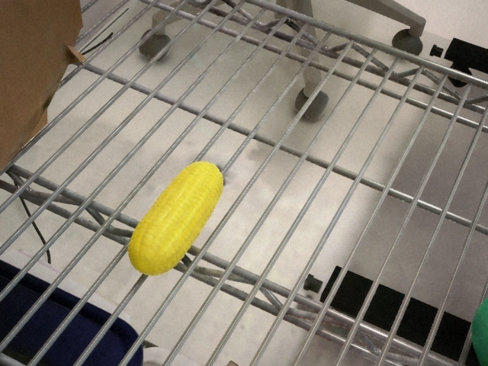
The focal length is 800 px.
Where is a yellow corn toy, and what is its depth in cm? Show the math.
Location: (151, 247)
Endpoints: (154, 201), (198, 234)
Size in the image = √((198 − 154)² + (234 − 201)²) = 55 px
Physical size ≈ 3.2 cm
Distance = focal length × physical size ÷ size in the image = 800 × 3.2 ÷ 55 = 46.5 cm
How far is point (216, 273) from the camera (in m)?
0.485
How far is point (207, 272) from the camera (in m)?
0.488
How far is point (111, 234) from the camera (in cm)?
51.0
